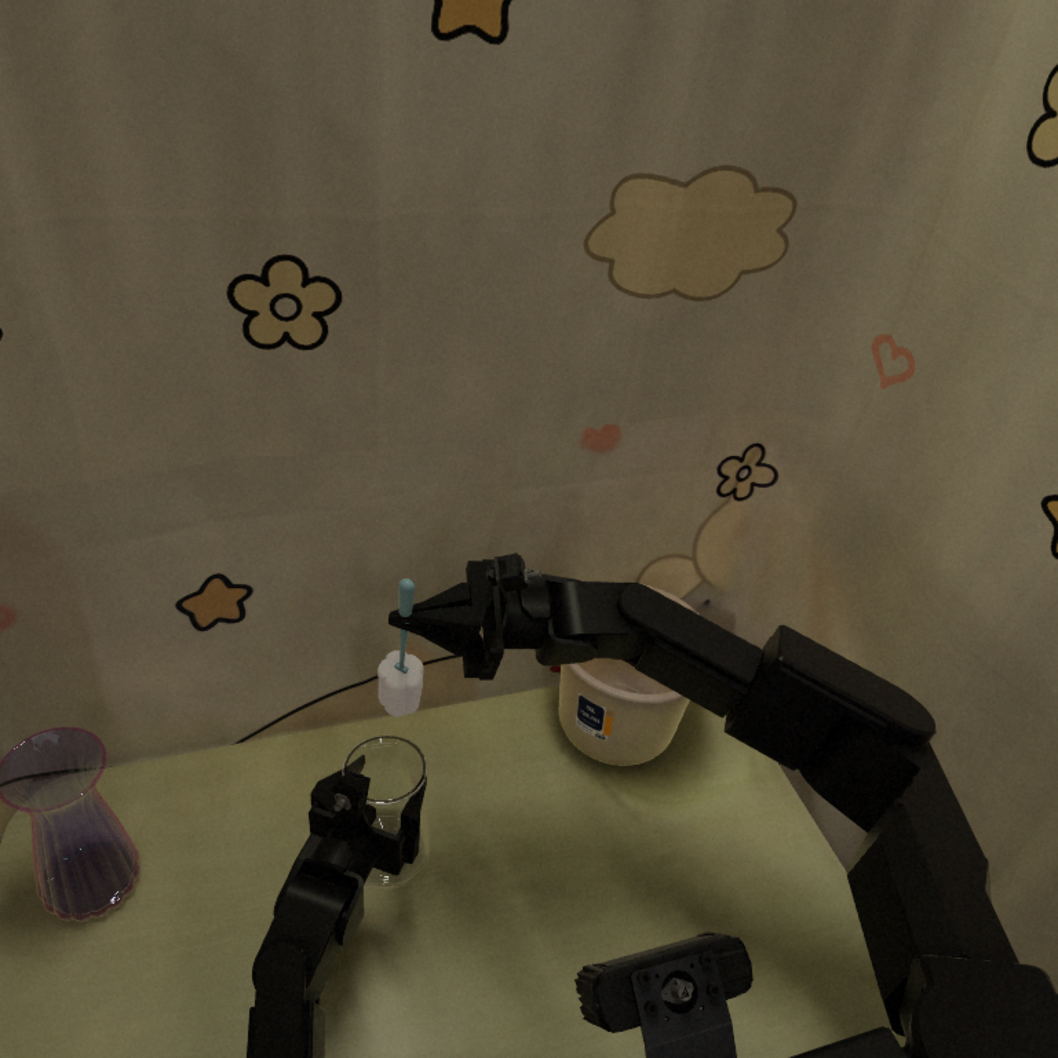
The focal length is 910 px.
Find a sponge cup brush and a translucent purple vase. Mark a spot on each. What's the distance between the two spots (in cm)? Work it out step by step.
Sponge cup brush: at (407, 675), depth: about 95.0 cm
Translucent purple vase: at (87, 856), depth: about 96.7 cm
Gap across the image: about 39.5 cm
Depth gap = 96.7 - 95.0 = 1.7 cm
Total distance = sqrt(gap across the image^2 + depth gap^2) = sqrt(39.5^2 + 1.7^2) = 39.5 cm
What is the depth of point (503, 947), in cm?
104.2
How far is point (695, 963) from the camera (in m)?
0.49
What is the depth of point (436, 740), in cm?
125.7
